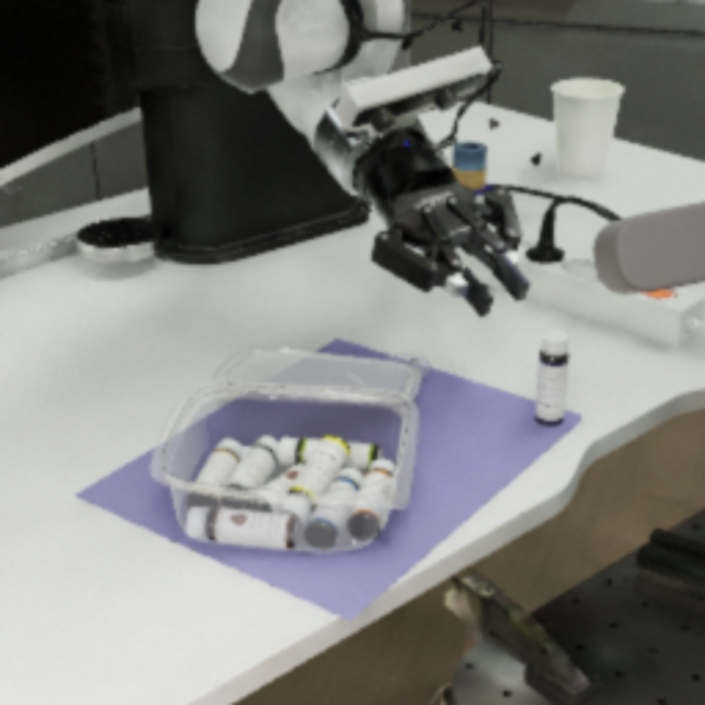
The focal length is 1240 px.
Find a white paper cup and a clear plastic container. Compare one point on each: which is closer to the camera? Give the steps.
White paper cup: at (579, 106), depth ≈ 149.3 cm
Clear plastic container: at (262, 397), depth ≈ 95.4 cm
Depths: 95.4 < 149.3
Answer: clear plastic container
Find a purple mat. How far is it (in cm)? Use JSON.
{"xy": [453, 425], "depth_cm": 101.7}
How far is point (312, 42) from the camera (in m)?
0.997
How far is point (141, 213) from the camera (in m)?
1.467
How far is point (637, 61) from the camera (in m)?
2.264
